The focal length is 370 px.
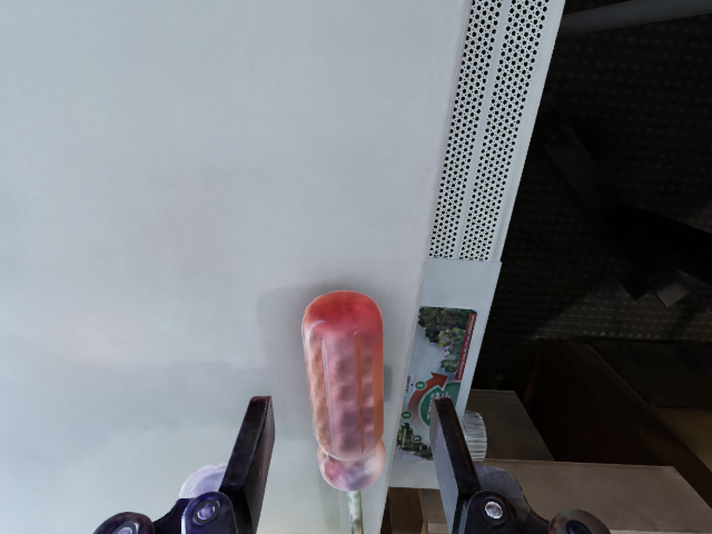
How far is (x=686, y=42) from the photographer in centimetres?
78.4

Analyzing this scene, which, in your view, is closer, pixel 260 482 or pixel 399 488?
pixel 260 482

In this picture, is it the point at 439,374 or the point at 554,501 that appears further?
the point at 554,501

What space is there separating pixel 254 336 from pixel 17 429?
0.129m

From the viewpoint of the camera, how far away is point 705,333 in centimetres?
107.6

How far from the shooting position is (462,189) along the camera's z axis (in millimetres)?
301

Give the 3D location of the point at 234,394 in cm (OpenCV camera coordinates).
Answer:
(-5.4, 5.6, 16.3)

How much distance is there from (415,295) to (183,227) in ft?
0.290

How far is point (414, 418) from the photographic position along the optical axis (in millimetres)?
397

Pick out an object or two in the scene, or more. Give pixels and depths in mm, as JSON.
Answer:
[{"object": "red screwdriver", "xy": [337, 339], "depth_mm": 115}]

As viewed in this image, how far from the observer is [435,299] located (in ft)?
1.109

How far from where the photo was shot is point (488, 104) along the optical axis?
272 mm

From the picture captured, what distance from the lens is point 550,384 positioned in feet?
3.394

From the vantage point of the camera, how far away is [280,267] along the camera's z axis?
5.39 inches

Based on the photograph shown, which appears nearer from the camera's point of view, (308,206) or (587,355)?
(308,206)

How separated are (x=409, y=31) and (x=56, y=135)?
0.115 m

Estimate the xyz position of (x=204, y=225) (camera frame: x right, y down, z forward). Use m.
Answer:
(-0.054, -0.015, 0.130)

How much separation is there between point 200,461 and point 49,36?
0.586 feet
